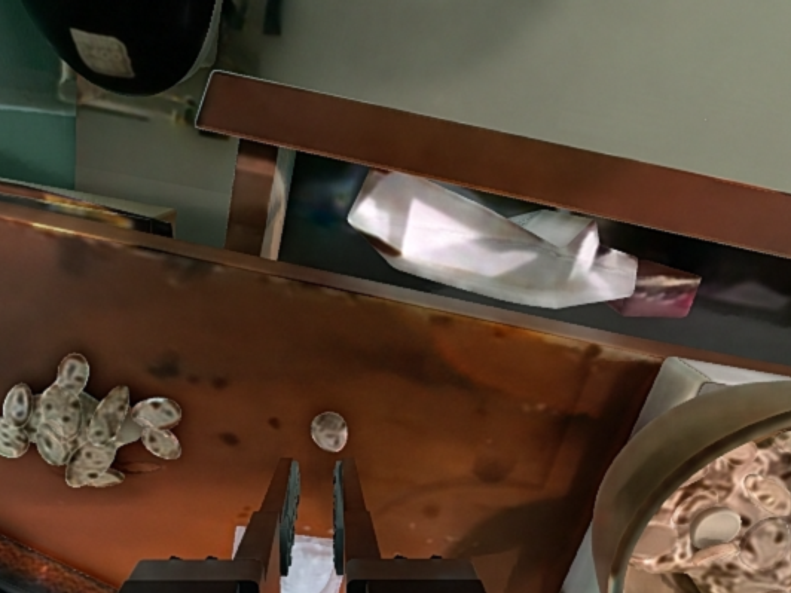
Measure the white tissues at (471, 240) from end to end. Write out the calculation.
True size ≈ 15.9 cm
Edges: (349, 211), (634, 280)
Size in the image = √((634 - 349)² + (280 - 211)²) = 293 px
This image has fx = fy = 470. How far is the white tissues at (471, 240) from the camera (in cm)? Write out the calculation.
Depth = focal length · true size / size in the image = 470 · 15.9 / 293 = 25.5 cm
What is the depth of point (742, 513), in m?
0.146
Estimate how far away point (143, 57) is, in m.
0.544
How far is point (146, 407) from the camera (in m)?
0.178
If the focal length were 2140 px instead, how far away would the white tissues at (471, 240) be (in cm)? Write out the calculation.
Depth = focal length · true size / size in the image = 2140 · 15.9 / 293 = 116.1 cm
